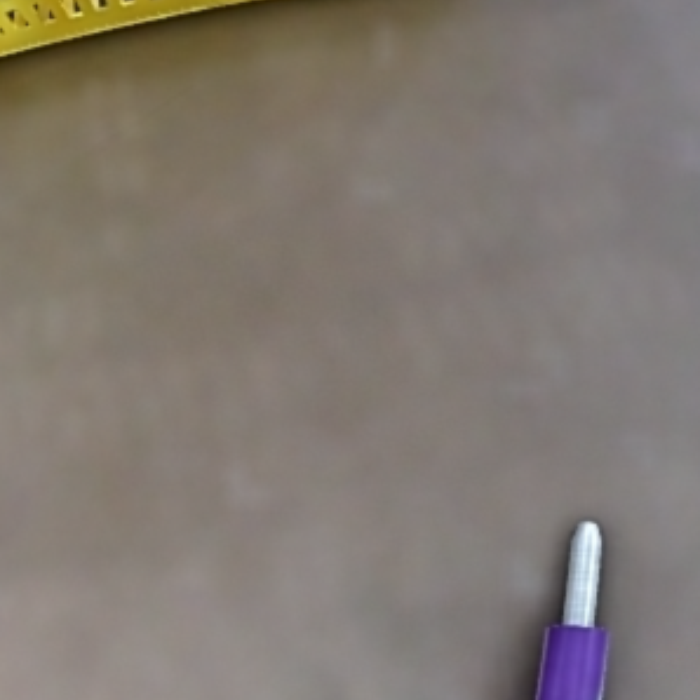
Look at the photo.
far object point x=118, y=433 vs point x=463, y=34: point x=463, y=34
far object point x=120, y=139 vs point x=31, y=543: point x=120, y=139
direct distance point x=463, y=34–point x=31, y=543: 26.7 centimetres
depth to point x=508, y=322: 27.5 centimetres
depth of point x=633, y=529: 25.3 centimetres
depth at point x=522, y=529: 25.3 centimetres
